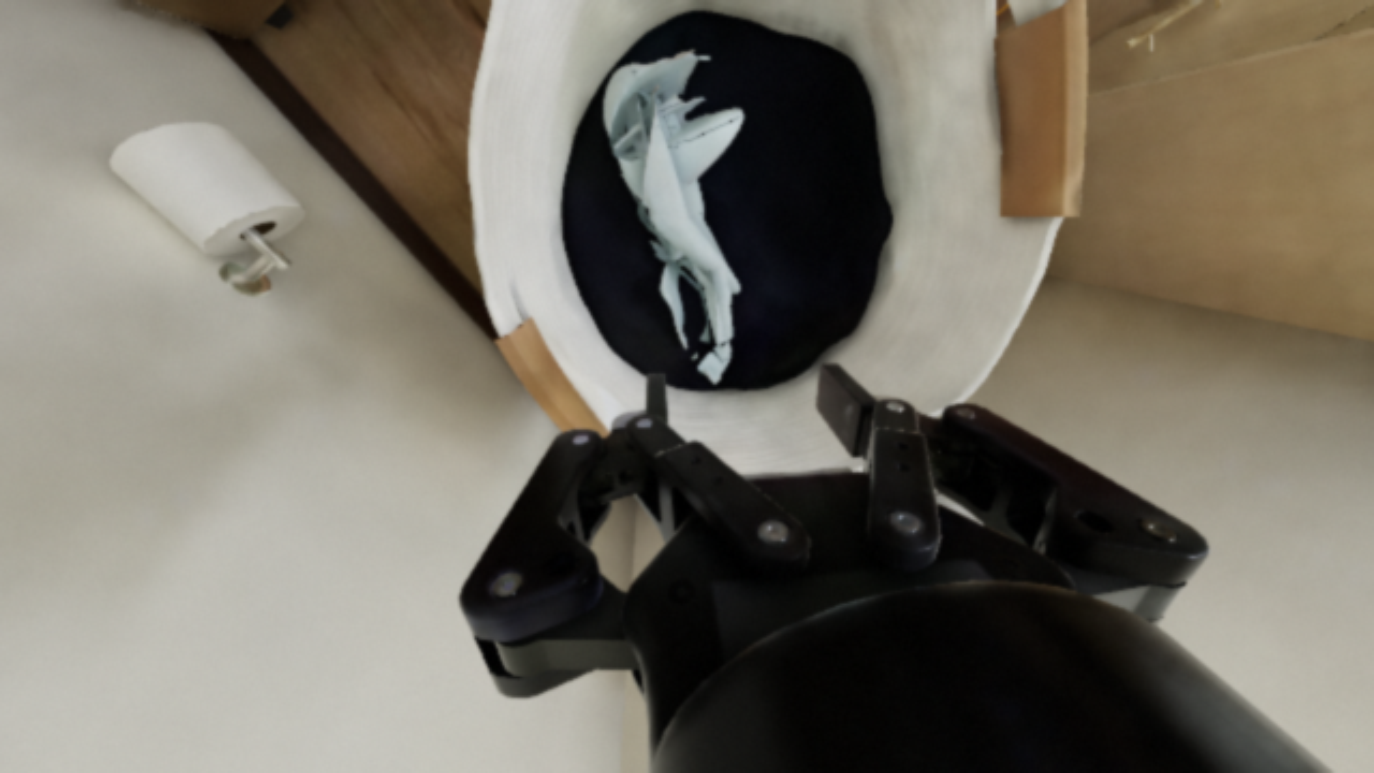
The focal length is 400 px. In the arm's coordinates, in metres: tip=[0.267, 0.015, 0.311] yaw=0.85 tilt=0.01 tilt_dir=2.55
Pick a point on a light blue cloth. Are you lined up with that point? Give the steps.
Light blue cloth: at (681, 164)
Going straight down, the gripper lands at: (690, 270)
Offset right in the picture ≈ -0.008 m
Offset up in the picture ≈ 0.098 m
Picture right, in the arm's axes = (cos(yaw), sin(yaw)) = (cos(0.85), sin(0.85)) = (0.660, 0.751)
Picture up, in the arm's axes = (-sin(yaw), cos(yaw)) = (-0.751, 0.660)
Move = offset right * picture right + offset up * picture up = -0.008 * (0.660, 0.751) + 0.098 * (-0.751, 0.660) = (-0.079, 0.059) m
New position = tip + move = (0.267, 0.015) + (-0.079, 0.059) = (0.188, 0.074) m
Distance to move = sqrt((-0.079)^2 + 0.059^2) = 0.099 m
Lined up (within 0.02 m)? 0.099 >= 0.02, so no
